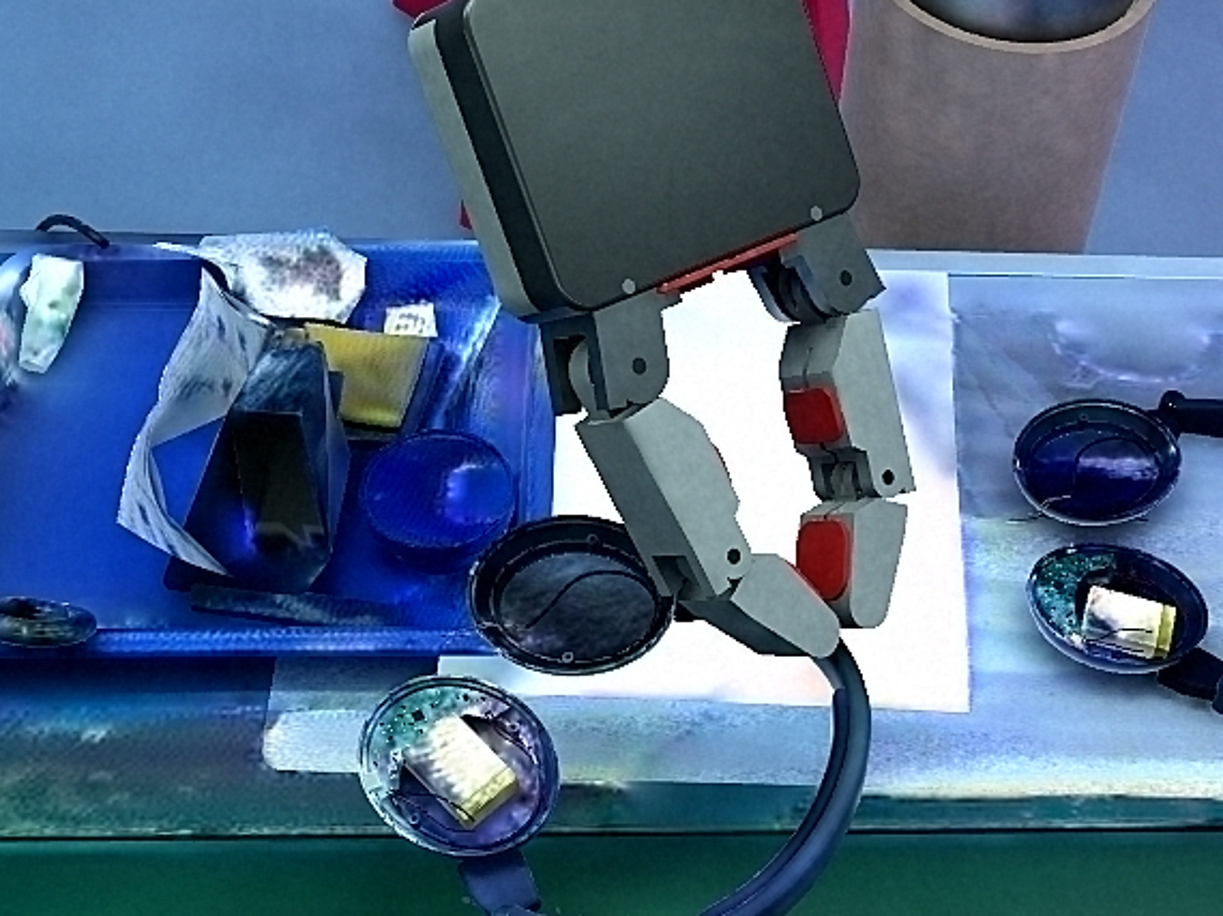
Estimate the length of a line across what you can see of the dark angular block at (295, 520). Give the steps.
True size ≈ 12.3 cm
Opposite edges: (279, 623), (323, 343)
Size in the image = √((323 - 279)² + (623 - 343)²) = 283 px
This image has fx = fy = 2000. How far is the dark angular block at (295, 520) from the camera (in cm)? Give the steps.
Depth = focal length × true size / size in the image = 2000 × 12.3 / 283 = 86.9 cm
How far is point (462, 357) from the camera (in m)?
0.966
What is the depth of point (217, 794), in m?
0.818
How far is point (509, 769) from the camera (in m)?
0.736
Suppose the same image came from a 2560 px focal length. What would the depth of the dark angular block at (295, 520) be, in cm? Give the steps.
Depth = focal length × true size / size in the image = 2560 × 12.3 / 283 = 111.3 cm
